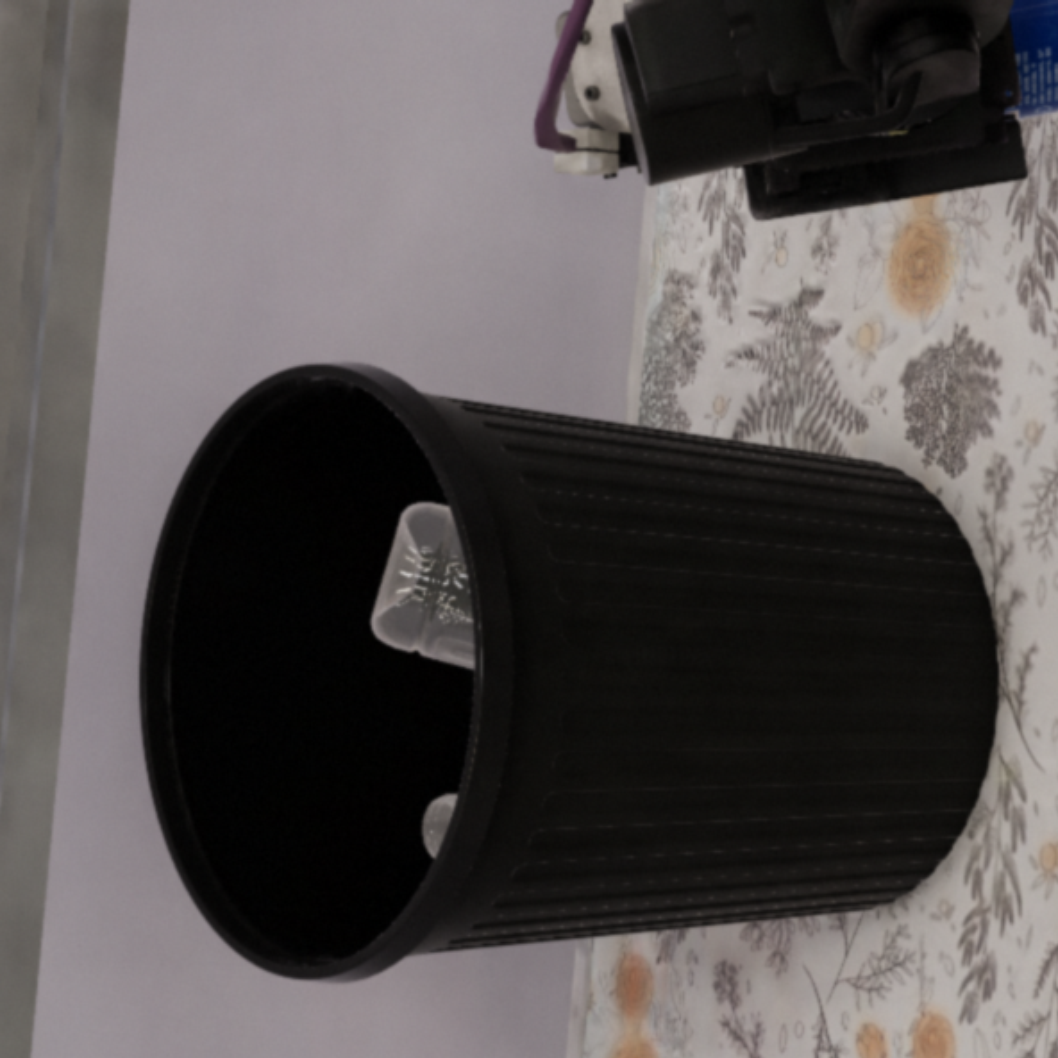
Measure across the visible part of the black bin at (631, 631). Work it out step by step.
Real size ~ 34.2 cm
Edges: (141, 635), (979, 796)
Apparent size = sqrt((979 - 141)**2 + (796 - 635)**2) = 853 px
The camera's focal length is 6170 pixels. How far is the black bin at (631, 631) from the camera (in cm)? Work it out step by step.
Distance from the camera = focal length * real size / apparent size = 6170 * 34.2 / 853 = 247.4 cm
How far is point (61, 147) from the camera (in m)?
1.250
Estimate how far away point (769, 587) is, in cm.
239.9
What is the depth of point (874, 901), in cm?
251.3
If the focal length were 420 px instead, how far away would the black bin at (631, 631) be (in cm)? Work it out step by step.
Distance from the camera = focal length * real size / apparent size = 420 * 34.2 / 853 = 16.8 cm
